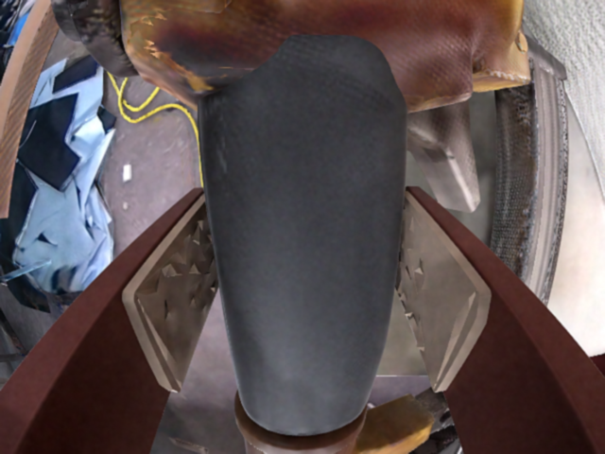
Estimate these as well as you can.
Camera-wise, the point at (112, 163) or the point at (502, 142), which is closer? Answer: In the comparison between the point at (112, 163) and the point at (502, 142), the closer to the camera is the point at (502, 142).
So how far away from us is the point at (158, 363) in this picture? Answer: The point at (158, 363) lies at roughly 37 mm from the camera.
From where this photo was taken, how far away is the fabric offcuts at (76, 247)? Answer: The distance between the lens and the fabric offcuts at (76, 247) is 775 mm.
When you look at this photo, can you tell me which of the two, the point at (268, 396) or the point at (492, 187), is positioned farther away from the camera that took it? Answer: Between the point at (492, 187) and the point at (268, 396), the one that lies farther from the camera is the point at (492, 187).
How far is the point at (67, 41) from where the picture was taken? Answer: The distance between the lens and the point at (67, 41) is 808 mm.
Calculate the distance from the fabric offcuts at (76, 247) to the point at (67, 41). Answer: Measured point to point, the fabric offcuts at (76, 247) and the point at (67, 41) are 915 mm apart.
